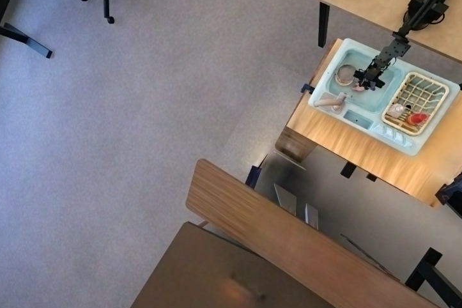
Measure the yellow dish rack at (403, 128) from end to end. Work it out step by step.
Real size ≈ 18.6 cm
Edge pixels: (398, 128), (430, 79)
Apparent size = √((430 - 398)² + (128 - 79)²) = 59 px
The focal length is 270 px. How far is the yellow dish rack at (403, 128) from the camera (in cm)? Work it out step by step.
Distance from the camera = focal length × real size / apparent size = 270 × 18.6 / 59 = 85.1 cm
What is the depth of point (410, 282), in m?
1.53
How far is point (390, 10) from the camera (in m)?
1.02
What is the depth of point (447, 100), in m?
0.86
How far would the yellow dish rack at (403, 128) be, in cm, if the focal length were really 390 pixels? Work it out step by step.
Distance from the camera = focal length × real size / apparent size = 390 × 18.6 / 59 = 122.9 cm
